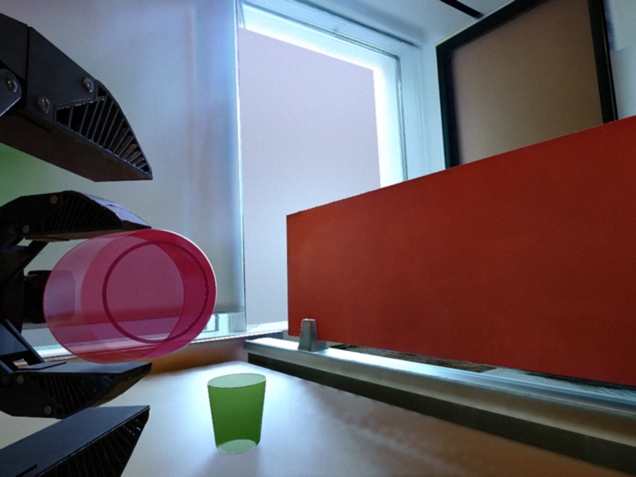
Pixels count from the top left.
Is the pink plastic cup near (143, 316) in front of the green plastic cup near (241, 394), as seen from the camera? Yes
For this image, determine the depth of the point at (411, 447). Approximately 50.2 centimetres
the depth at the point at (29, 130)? Approximately 11.6 centimetres
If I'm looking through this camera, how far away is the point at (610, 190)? Approximately 48.3 centimetres
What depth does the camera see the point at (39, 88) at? Approximately 11.1 centimetres
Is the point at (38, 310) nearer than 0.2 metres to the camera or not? No
